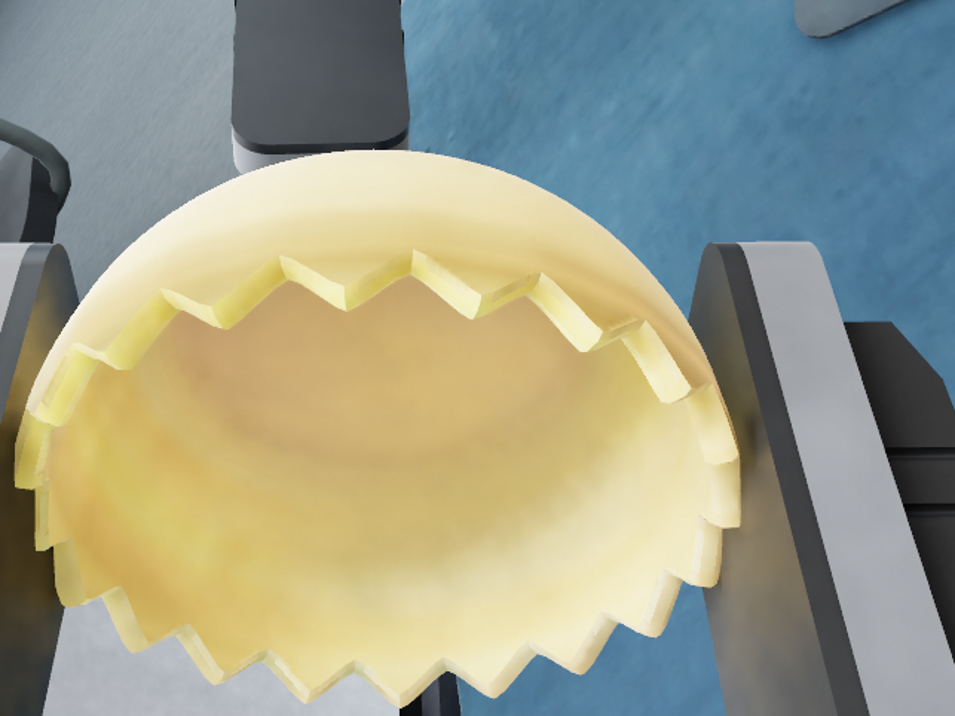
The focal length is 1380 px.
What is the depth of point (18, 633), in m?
0.085
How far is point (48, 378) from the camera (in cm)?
8.1
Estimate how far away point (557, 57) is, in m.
0.628
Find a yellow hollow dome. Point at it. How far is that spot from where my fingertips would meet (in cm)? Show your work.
Where the fingertips would meet: pixel (384, 375), depth ≈ 9.8 cm
Yellow hollow dome: pixel (287, 468), depth ≈ 10.9 cm
Forward = object depth − fingertip depth = 10.9 − 9.8 = 1.1 cm
Right of the fingertips ≈ -0.8 cm
Down from the fingertips ≈ 0.9 cm
Total distance = √(forward² + right² + down²) = √(1.1² + (-0.8)² + 0.9²) = 1.6 cm
